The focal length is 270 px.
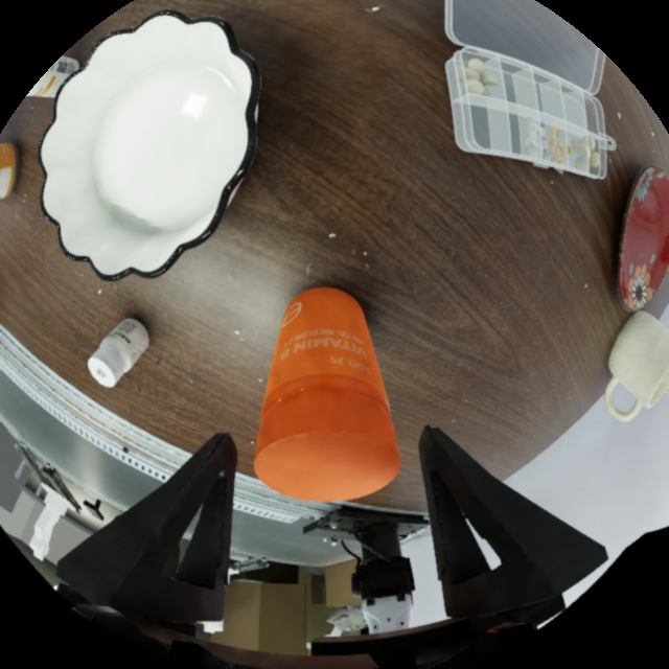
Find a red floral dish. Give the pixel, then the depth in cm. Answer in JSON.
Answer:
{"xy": [631, 286], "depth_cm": 15.4}

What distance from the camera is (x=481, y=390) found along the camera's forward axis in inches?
8.65

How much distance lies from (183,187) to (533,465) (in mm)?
615

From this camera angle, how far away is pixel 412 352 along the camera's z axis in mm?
192

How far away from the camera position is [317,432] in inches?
2.79

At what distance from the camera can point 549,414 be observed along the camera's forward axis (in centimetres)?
25.9

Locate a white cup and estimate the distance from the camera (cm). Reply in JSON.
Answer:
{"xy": [632, 346], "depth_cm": 17.2}

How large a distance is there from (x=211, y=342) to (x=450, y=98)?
0.22m

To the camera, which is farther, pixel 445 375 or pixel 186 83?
pixel 445 375

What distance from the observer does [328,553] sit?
0.52 metres

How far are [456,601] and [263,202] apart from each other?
7.93 inches

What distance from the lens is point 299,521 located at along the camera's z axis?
0.36 m

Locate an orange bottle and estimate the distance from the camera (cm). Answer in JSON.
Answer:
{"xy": [342, 358], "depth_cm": 10.0}

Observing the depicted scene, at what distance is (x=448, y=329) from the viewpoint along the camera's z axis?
18.3cm

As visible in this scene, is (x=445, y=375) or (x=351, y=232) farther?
(x=445, y=375)

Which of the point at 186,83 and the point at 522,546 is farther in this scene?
the point at 186,83

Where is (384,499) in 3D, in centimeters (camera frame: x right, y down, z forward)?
(7.1, 23.5, 33.0)

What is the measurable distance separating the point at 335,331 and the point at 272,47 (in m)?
0.16

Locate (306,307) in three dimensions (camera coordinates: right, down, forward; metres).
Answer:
(-0.014, -0.014, 0.138)

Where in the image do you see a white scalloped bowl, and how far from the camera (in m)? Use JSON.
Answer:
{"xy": [152, 134], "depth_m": 0.097}

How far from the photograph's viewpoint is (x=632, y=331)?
174mm
